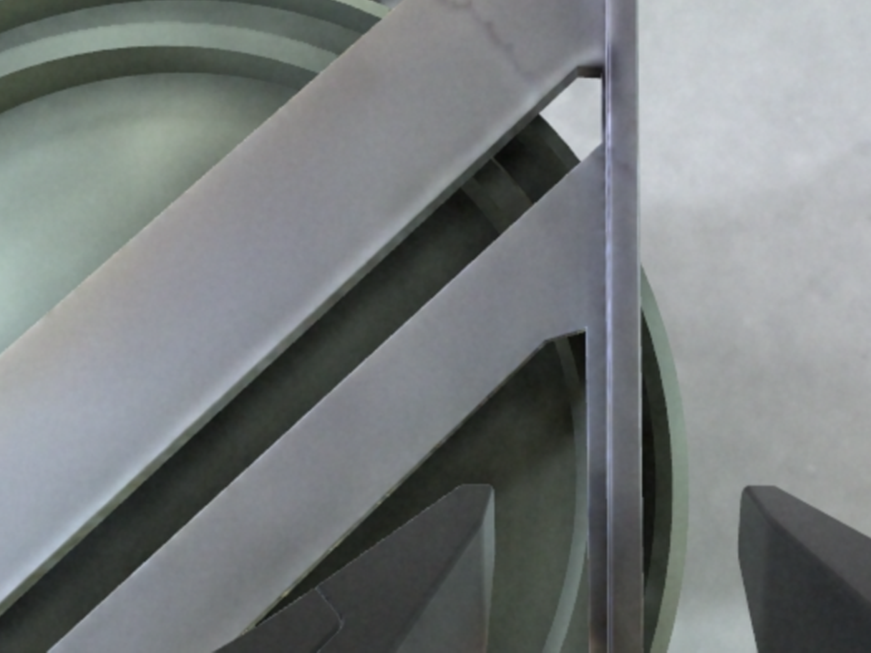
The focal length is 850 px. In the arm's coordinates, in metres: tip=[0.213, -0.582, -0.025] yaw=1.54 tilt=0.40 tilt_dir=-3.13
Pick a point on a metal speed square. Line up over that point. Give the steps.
Metal speed square: at (495, 4)
Going straight down, the gripper lands at: (612, 513)
Offset right in the image ≈ -0.018 m
Offset up in the image ≈ 0.073 m
Image right, in the arm's axes = (cos(yaw), sin(yaw)) = (cos(1.54), sin(1.54)) = (0.031, 1.000)
Image up, in the arm's axes = (-sin(yaw), cos(yaw)) = (-1.000, 0.031)
Move = offset right × image right + offset up × image up = -0.018 × (0.031, 1.000) + 0.073 × (-1.000, 0.031) = (-0.074, -0.016) m
Goal = tip + move = (0.213, -0.582) + (-0.074, -0.016) = (0.139, -0.598) m
Length of the move = √((-0.074)² + (-0.016)²) = 0.076 m
Lined up already (within 0.02 m)? 0.076 ≥ 0.02, so no
